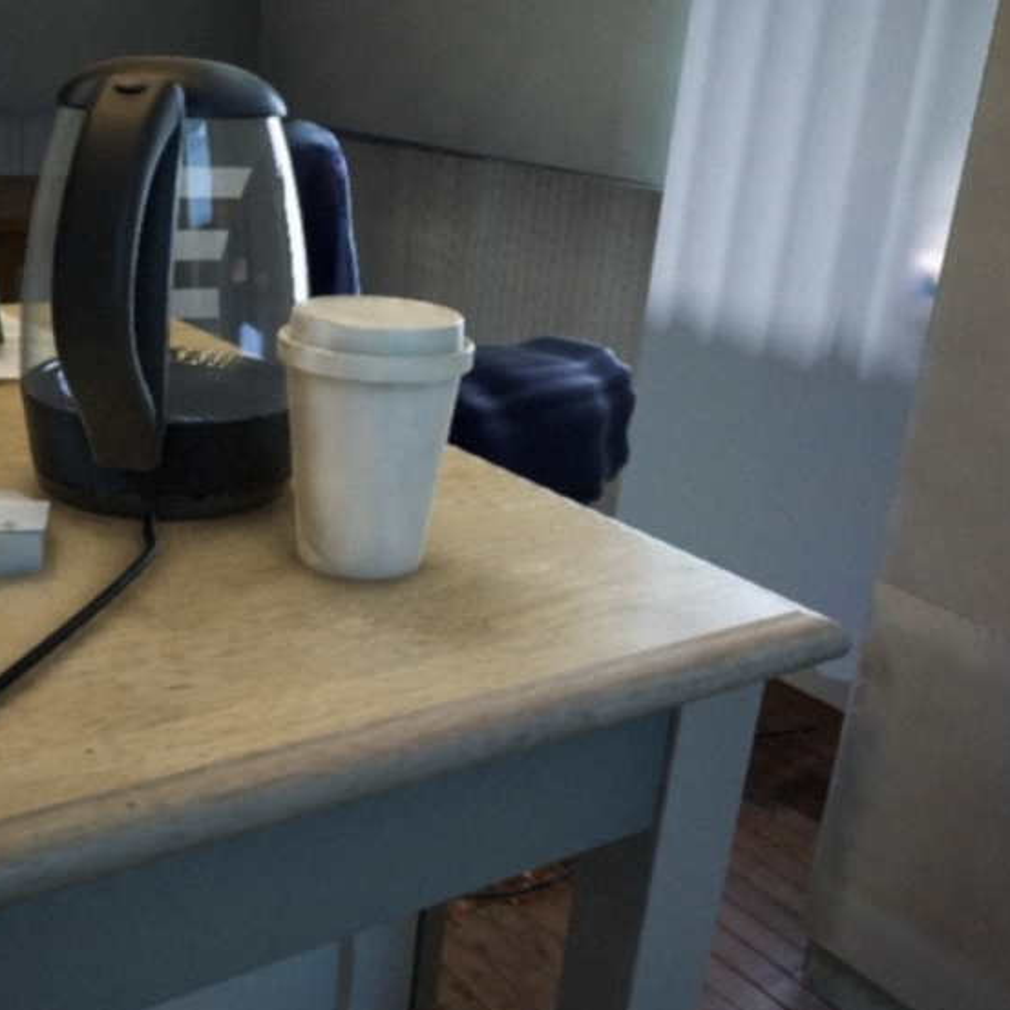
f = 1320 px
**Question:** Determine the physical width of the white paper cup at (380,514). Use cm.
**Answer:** 6.8 cm

